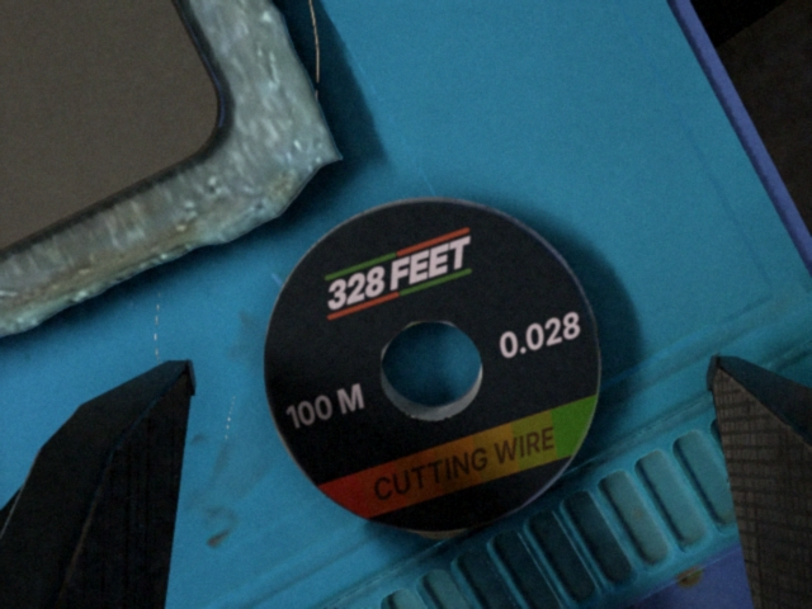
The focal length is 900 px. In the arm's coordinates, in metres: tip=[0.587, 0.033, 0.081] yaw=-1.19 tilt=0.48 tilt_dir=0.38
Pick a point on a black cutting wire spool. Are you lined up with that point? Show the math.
Black cutting wire spool: at (536, 335)
Where the gripper would land: (457, 327)
Error right in the image ≈ 0.011 m
Error up in the image ≈ -0.001 m
Image right, in the arm's axes = (cos(yaw), sin(yaw)) = (cos(-1.19), sin(-1.19)) = (0.372, -0.928)
Image up, in the arm's axes = (-sin(yaw), cos(yaw)) = (0.928, 0.372)
Move = error right * image right + error up * image up = 0.011 * (0.372, -0.928) + (-0.001) * (0.928, 0.372) = (0.003, -0.011) m
New position = tip + move = (0.587, 0.033) + (0.003, -0.011) = (0.590, 0.022) m
Length of the move = sqrt(0.003^2 + (-0.011)^2) = 0.011 m
Lined up (within 0.02 m)? 0.011 < 0.02, so yes
